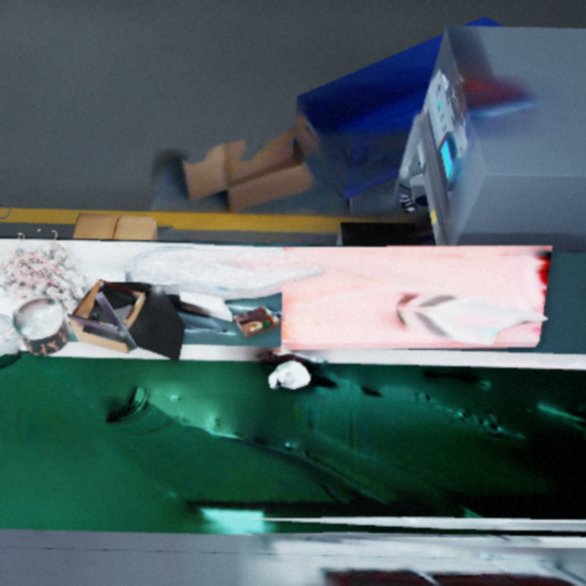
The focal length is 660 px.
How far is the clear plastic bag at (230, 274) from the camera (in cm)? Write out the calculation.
Real size ≈ 51.7 cm
Edge pixels: (124, 267), (303, 279)
Apparent size = √((303 - 124)² + (279 - 267)²) = 179 px
Depth = focal length · real size / apparent size = 660 · 51.7 / 179 = 190.6 cm
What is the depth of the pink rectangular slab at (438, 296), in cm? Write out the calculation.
Real size ≈ 74.4 cm
Edge pixels: (282, 298), (544, 296)
Apparent size = √((544 - 282)² + (298 - 296)²) = 262 px
Depth = focal length · real size / apparent size = 660 · 74.4 / 262 = 187.4 cm
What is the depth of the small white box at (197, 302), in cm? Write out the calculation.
Real size ≈ 14.0 cm
Edge pixels: (180, 298), (229, 310)
Apparent size = √((229 - 180)² + (310 - 298)²) = 50 px
Depth = focal length · real size / apparent size = 660 · 14.0 / 50 = 184.8 cm
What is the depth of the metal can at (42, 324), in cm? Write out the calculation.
Real size ≈ 16.4 cm
Edge pixels: (28, 297), (56, 352)
Apparent size = √((56 - 28)² + (352 - 297)²) = 62 px
Depth = focal length · real size / apparent size = 660 · 16.4 / 62 = 174.6 cm
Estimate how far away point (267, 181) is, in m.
3.159
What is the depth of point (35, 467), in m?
1.606
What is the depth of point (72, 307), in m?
1.841
